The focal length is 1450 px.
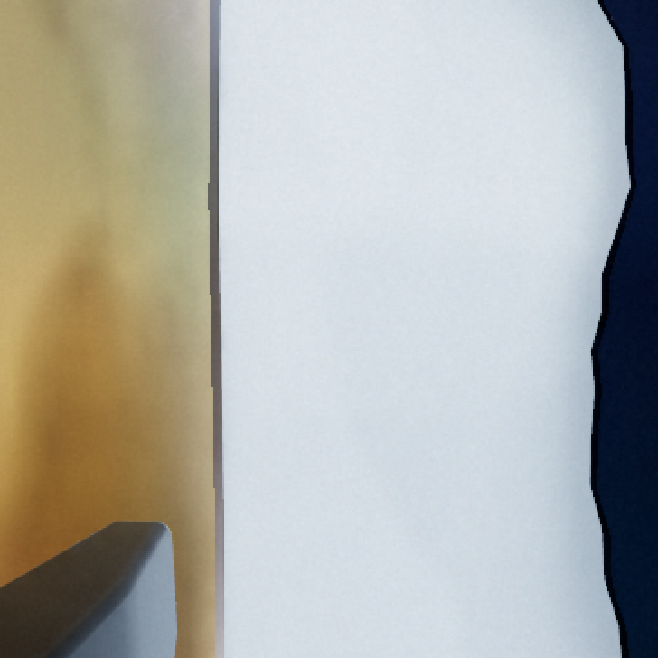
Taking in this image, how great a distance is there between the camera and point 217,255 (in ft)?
0.423

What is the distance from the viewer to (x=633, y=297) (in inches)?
4.68

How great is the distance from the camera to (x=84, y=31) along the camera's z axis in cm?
12.6

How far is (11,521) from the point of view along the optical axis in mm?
133

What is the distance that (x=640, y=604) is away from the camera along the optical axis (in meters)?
0.121

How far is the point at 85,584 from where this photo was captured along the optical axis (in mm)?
92

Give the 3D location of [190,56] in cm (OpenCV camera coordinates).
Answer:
(-1.2, -2.3, 12.6)

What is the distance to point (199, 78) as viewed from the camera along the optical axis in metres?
0.126

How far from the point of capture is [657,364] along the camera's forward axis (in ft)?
0.393

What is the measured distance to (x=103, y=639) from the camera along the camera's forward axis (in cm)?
8.8
